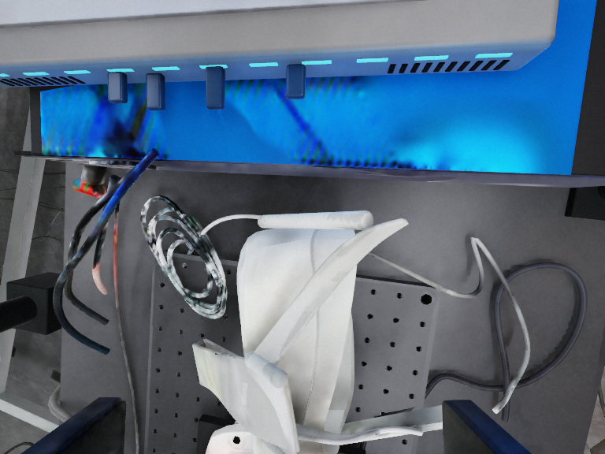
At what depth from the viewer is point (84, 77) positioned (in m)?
0.202

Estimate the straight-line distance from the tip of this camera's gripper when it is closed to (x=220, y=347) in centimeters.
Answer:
17.0

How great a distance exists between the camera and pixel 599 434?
97.8cm

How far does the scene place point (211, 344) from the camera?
25.3cm

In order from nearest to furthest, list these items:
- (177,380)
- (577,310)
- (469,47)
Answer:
(469,47) → (577,310) → (177,380)

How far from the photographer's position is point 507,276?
0.878ft

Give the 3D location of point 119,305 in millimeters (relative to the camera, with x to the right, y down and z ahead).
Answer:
(-213, 91, 326)

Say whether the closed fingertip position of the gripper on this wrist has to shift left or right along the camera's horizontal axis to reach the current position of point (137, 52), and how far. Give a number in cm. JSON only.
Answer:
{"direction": "left", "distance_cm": 10.0}

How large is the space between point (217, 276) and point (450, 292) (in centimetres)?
22.4

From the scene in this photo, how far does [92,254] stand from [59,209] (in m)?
1.180

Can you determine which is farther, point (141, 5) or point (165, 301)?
point (165, 301)

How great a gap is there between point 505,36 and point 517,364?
11.48 inches

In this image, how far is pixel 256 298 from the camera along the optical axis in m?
0.193

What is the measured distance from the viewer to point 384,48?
158mm

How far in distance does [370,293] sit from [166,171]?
25.8 centimetres

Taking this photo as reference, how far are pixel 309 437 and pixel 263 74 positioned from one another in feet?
0.803

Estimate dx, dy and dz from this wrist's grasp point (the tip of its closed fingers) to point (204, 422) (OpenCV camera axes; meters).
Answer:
(-0.096, 0.143, 0.200)

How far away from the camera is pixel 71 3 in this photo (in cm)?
17.6

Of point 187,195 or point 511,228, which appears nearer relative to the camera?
point 511,228

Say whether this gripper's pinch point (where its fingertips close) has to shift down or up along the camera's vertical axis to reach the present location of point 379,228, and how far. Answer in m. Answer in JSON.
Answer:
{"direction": "up", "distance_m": 0.056}

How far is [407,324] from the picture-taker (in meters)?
0.279

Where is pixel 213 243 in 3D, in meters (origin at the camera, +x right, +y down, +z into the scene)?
(-0.100, 0.018, 0.314)

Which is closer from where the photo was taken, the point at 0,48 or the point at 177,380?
the point at 0,48

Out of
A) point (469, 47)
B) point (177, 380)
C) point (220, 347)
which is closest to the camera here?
point (469, 47)

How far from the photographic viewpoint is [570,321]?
0.883 feet

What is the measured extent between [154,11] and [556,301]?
401 mm

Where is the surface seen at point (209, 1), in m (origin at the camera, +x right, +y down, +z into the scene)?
(-0.054, -0.132, 0.164)
